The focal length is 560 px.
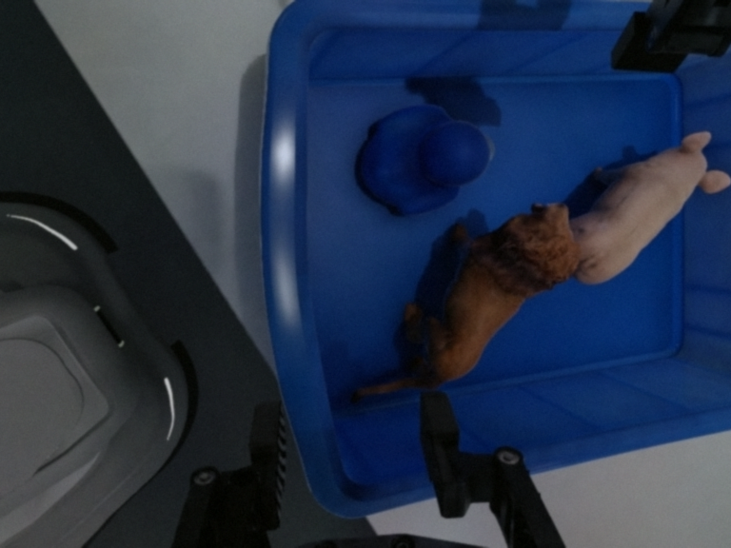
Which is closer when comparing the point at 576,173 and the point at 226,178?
the point at 226,178

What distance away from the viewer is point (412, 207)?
9.85 inches

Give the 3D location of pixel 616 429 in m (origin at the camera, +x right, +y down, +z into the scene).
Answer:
(0.102, 0.064, 0.234)

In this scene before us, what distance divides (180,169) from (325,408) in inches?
4.75

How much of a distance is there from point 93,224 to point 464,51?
0.807m

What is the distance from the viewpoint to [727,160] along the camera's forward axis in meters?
0.288

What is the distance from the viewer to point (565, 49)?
0.777 ft

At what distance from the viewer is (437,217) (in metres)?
0.274

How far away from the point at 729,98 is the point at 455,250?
0.502 feet

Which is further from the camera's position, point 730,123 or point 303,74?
point 730,123

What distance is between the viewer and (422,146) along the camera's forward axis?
238mm

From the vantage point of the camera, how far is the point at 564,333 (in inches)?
11.95

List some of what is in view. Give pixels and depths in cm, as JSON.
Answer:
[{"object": "pink pig doll", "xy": [619, 221], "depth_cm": 25.1}, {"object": "blue toy", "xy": [440, 161], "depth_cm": 22.9}, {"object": "brown lion doll", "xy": [475, 310], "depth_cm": 23.1}]

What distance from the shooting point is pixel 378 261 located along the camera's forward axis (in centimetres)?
26.6

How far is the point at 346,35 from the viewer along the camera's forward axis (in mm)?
192

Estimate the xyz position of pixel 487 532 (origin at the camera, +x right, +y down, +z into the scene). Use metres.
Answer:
(0.065, 0.139, 0.305)

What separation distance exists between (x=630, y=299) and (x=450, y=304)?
0.134m

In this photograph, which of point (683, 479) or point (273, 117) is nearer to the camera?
point (273, 117)
